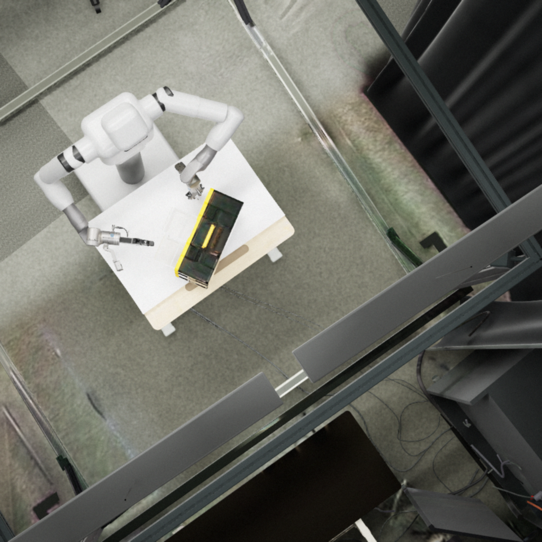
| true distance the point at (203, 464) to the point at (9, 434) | 1.0 m |
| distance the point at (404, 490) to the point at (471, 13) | 2.5 m |
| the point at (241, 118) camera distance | 4.3 m |
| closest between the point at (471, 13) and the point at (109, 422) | the point at (471, 13) |
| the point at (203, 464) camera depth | 5.4 m |
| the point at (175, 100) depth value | 4.2 m |
